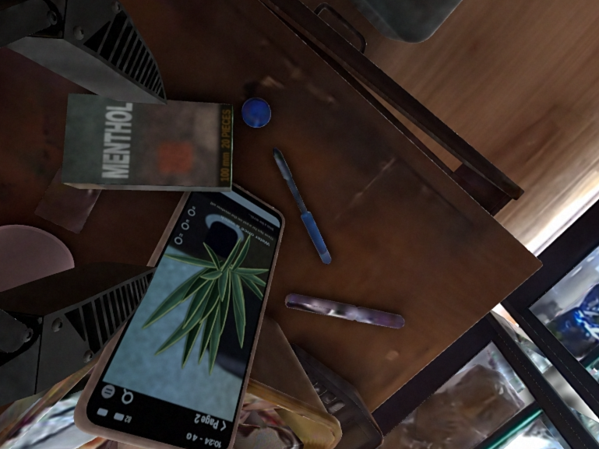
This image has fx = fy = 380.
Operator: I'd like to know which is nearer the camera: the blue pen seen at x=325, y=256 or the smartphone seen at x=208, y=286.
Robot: The smartphone.
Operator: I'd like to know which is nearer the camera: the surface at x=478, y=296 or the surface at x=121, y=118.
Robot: The surface at x=121, y=118.
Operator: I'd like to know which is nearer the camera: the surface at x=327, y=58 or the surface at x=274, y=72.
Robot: The surface at x=274, y=72.
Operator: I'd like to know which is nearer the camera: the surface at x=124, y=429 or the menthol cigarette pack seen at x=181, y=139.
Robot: The surface at x=124, y=429.
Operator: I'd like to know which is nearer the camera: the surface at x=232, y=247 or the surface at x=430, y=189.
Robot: The surface at x=232, y=247.
